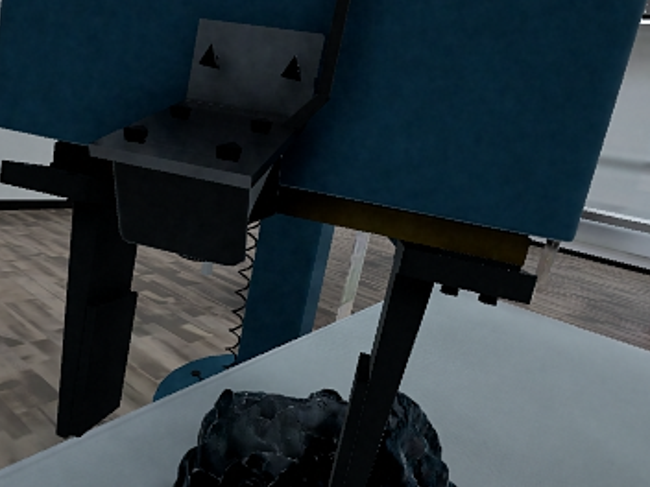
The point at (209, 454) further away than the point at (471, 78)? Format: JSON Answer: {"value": true}
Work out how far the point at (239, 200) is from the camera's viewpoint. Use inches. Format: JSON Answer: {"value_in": 2.8}
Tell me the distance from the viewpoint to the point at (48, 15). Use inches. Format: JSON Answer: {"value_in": 4.0}
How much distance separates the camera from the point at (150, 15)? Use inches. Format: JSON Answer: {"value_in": 3.9}
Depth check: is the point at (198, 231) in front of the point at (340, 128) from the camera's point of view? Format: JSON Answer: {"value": true}
